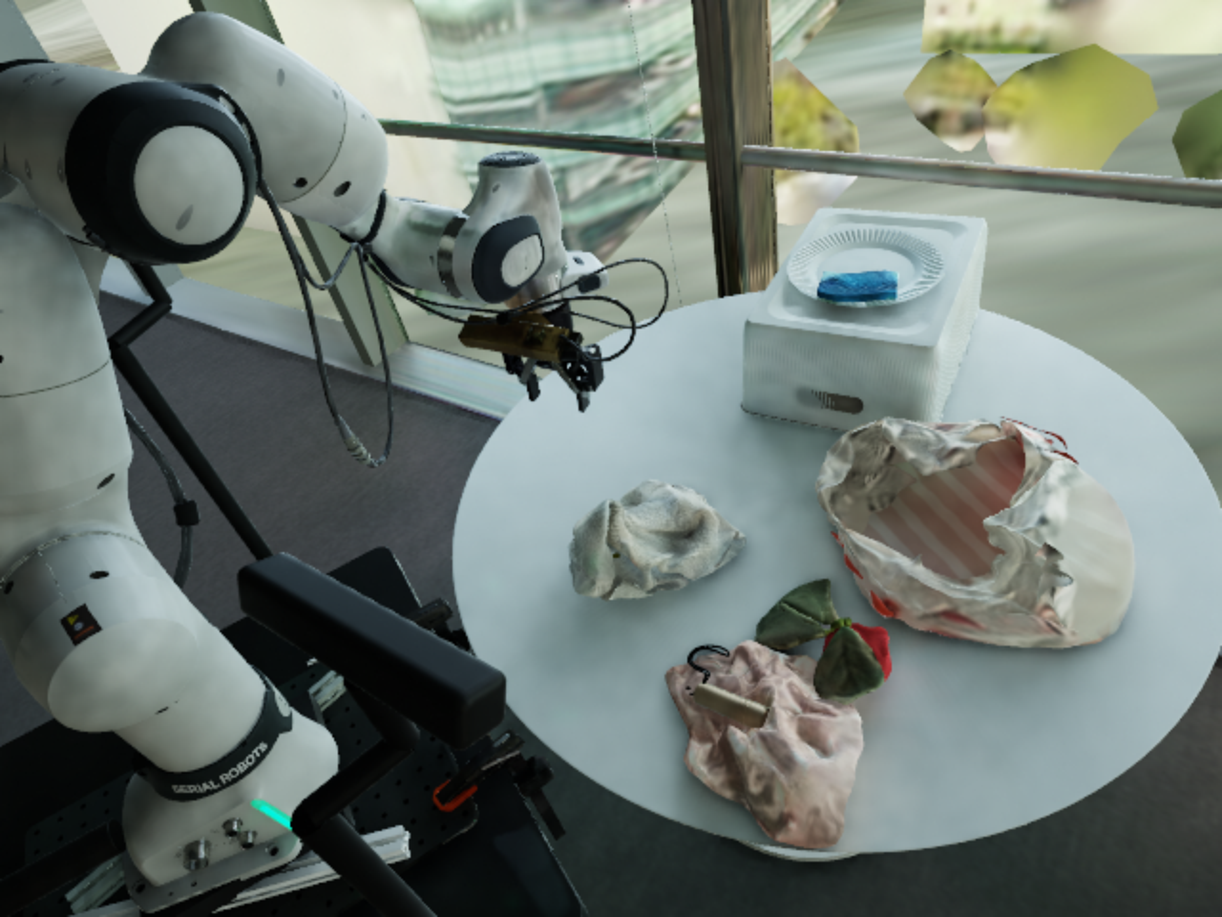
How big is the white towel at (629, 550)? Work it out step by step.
Physical span ≈ 20.0 cm
Edge pixels: (572, 579), (713, 508)
Span in pixels = √((713 − 572)² + (579 − 508)²) = 158 px
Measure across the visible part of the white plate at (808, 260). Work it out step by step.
Physical span ≈ 22.6 cm
Edge pixels: (786, 267), (946, 267)
Span in pixels = 946 − 786 = 160 px
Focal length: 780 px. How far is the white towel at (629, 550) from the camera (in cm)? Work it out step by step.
Depth = focal length × physical span ÷ span in pixels = 780 × 20.0 ÷ 158 = 98.7 cm
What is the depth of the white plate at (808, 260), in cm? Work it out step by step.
Depth = focal length × physical span ÷ span in pixels = 780 × 22.6 ÷ 160 = 110.2 cm
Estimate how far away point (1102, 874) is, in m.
1.334
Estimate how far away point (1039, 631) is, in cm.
83.5
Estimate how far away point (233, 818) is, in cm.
73.3
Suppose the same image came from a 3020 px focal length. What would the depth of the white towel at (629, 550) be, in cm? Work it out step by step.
Depth = focal length × physical span ÷ span in pixels = 3020 × 20.0 ÷ 158 = 382.3 cm
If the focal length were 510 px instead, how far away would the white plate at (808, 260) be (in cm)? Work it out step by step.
Depth = focal length × physical span ÷ span in pixels = 510 × 22.6 ÷ 160 = 72.0 cm
